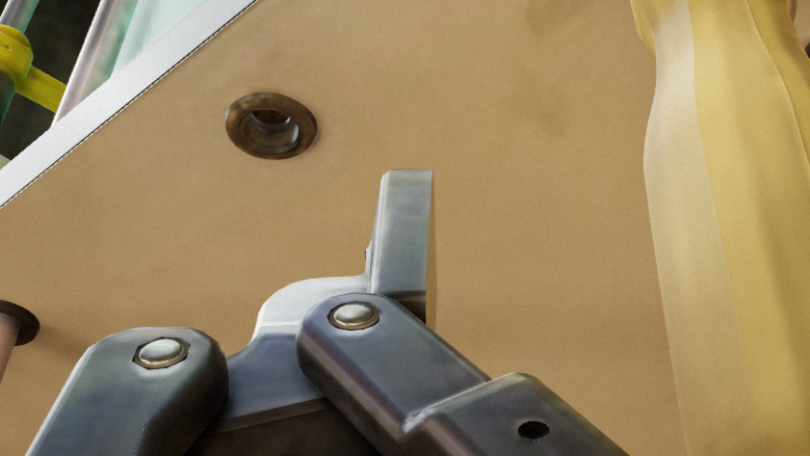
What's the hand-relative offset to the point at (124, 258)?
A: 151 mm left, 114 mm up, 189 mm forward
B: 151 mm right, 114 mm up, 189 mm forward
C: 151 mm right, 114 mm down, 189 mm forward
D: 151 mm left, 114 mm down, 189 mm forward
D: 151 mm left, 114 mm down, 189 mm forward

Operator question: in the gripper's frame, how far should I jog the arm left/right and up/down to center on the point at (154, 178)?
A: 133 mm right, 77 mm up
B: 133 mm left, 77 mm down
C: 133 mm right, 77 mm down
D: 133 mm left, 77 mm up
B: 133 mm left, 77 mm down

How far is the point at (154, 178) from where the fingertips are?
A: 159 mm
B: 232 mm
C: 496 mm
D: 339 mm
B: 232 mm

